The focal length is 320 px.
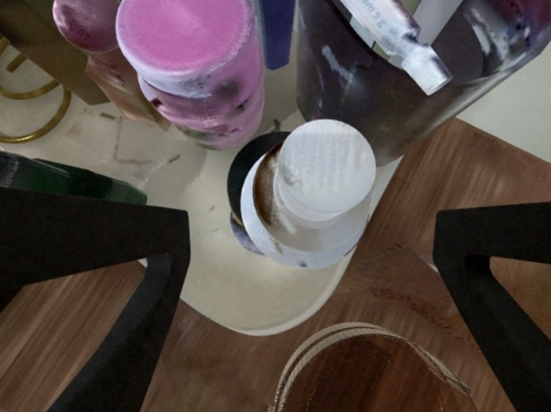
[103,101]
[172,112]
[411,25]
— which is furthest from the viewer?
[103,101]

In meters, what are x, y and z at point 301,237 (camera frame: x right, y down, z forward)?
(0.006, 0.007, 0.075)

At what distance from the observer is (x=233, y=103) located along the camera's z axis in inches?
6.63

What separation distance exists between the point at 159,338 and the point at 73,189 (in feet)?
0.427

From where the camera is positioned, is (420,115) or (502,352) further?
(420,115)

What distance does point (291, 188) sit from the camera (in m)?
0.052

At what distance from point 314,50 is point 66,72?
16.6cm

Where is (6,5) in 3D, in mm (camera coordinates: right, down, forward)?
(-132, -98, 148)

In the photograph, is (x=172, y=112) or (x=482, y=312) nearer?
(x=482, y=312)

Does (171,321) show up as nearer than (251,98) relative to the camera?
Yes

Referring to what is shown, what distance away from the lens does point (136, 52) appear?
0.136m

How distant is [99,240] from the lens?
47mm

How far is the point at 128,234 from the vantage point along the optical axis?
5.5 cm

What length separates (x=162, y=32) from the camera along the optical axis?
0.137 metres

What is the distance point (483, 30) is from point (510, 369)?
16.6 cm

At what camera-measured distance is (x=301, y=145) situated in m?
0.053

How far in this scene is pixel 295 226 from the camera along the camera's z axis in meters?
0.075

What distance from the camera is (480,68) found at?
0.160 metres

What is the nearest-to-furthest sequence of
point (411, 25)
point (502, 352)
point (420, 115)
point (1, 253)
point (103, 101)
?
point (1, 253) < point (502, 352) < point (411, 25) < point (420, 115) < point (103, 101)

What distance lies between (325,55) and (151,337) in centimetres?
13.6

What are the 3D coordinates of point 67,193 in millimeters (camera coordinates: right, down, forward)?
(-105, -7, 165)

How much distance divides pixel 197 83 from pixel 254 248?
101 mm

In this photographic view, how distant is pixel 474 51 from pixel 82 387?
211 millimetres
